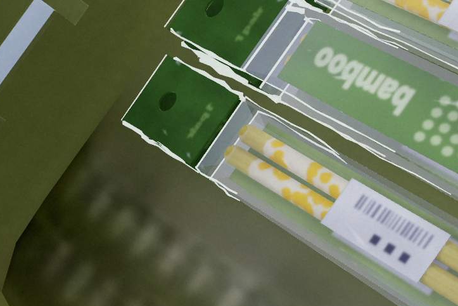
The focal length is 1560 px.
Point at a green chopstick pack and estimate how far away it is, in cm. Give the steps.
Location: (363, 75)
Edge pixels: (332, 119), (375, 36)
Size in the image = √((375 − 332)² + (119 − 36)²) = 93 px
Actual size ≈ 2.5 cm
Distance from the camera = focal length × actual size / size in the image = 1560 × 2.5 / 93 = 41.9 cm
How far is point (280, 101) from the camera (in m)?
0.441
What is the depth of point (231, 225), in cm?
43.5
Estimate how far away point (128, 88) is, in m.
0.487
